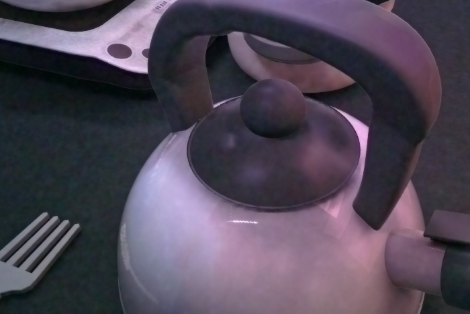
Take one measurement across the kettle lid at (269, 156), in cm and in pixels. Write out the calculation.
Physical size ≈ 3.8 cm
Endpoints: (241, 205), (305, 96)
Apparent size = √((305 − 241)² + (205 − 96)²) = 126 px
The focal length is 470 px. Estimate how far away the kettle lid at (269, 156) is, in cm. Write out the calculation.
Depth = focal length × physical size ÷ apparent size = 470 × 3.8 ÷ 126 = 14.2 cm
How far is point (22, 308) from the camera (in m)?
0.182
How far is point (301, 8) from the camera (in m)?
0.113
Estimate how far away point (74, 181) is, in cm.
23.3
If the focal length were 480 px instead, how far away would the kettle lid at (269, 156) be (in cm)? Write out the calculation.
Depth = focal length × physical size ÷ apparent size = 480 × 3.8 ÷ 126 = 14.5 cm
